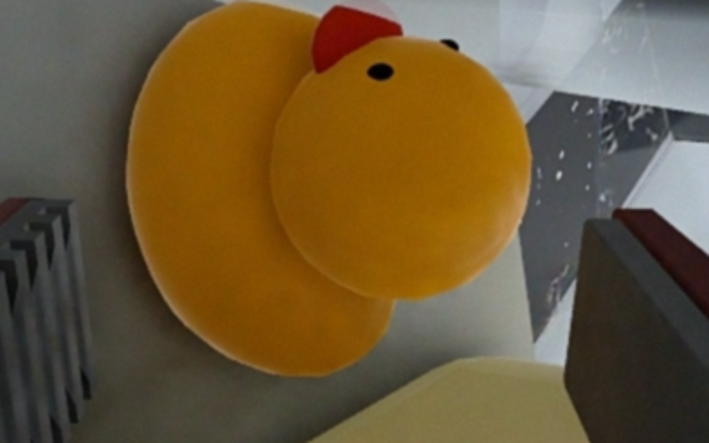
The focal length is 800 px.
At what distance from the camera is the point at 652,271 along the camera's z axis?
0.062 m

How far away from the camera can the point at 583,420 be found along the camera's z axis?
0.239 ft

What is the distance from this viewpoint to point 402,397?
148mm

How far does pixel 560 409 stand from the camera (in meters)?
0.132

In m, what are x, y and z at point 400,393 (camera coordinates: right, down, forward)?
(0.009, 0.033, 0.151)

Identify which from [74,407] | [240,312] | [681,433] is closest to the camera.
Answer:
[681,433]

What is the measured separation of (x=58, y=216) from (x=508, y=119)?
0.046m

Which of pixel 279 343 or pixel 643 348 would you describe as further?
pixel 279 343

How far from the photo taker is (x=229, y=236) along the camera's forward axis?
0.094m

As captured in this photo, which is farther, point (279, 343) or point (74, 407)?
point (279, 343)

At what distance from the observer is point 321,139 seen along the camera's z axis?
0.270 ft

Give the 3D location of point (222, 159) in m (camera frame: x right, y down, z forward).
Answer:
(-0.015, -0.007, 0.092)

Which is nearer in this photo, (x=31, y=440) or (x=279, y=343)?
(x=31, y=440)

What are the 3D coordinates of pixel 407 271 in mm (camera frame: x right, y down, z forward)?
(6, 5, 84)

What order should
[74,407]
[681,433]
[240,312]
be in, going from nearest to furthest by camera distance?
[681,433] < [74,407] < [240,312]

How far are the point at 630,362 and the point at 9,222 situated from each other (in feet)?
0.170

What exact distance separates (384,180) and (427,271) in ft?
0.037

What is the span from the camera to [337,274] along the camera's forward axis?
8.9 cm

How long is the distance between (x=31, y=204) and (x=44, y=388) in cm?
1.7

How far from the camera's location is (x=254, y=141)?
0.303 feet

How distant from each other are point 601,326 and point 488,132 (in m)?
0.024

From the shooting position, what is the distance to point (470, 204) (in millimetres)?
81

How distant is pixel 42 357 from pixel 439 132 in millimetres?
42
